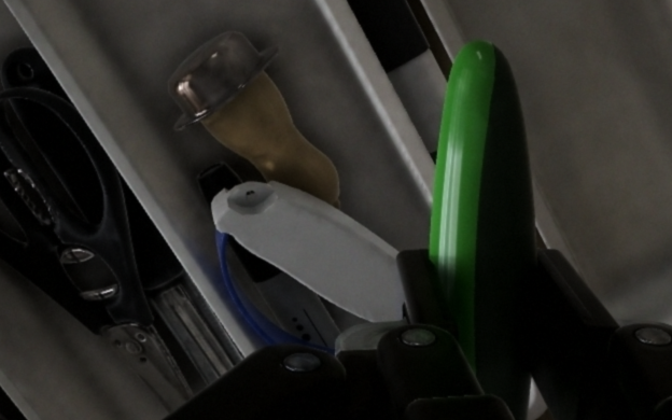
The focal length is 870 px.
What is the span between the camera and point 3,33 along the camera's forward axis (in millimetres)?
346

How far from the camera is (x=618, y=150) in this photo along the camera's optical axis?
14.83 inches

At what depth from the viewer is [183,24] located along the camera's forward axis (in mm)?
349

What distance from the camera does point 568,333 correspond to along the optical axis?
0.143 metres

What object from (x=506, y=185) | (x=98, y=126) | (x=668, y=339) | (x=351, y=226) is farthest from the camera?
(x=351, y=226)

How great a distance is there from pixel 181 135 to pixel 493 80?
0.237m

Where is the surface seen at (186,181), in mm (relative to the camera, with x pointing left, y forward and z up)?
(63, 364, 12)

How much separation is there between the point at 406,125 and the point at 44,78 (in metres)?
0.140

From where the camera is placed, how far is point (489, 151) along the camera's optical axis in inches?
5.77

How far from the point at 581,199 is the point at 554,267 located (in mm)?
237

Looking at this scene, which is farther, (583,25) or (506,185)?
(583,25)

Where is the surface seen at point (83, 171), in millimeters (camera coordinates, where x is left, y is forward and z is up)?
(101, 347, 15)

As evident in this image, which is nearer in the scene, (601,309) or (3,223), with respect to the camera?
(601,309)

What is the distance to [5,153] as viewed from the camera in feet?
1.086

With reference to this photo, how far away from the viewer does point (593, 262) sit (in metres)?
0.393

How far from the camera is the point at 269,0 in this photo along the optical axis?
0.348 meters

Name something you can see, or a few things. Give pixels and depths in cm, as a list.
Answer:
- black-handled scissors (155, 366): 38.0 cm
- wooden-handled utensil (210, 87): 32.0 cm
